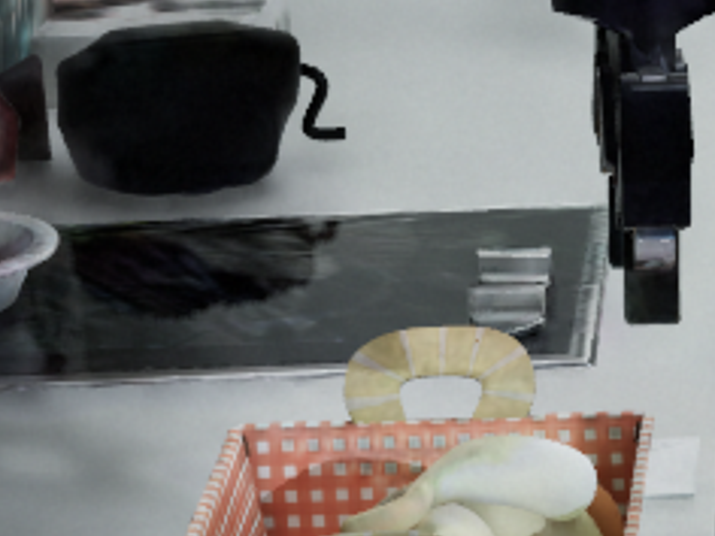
[request] In this picture, how far from the camera is the black container located at (231,95)? Round it.
[reply] 2.8 meters
[request] What depth does the camera see the point at (428,59) at? Round it.
[reply] 3.1 meters
[request] Distance of the point at (77,237) from the lens? Round it.
[reply] 2.7 meters
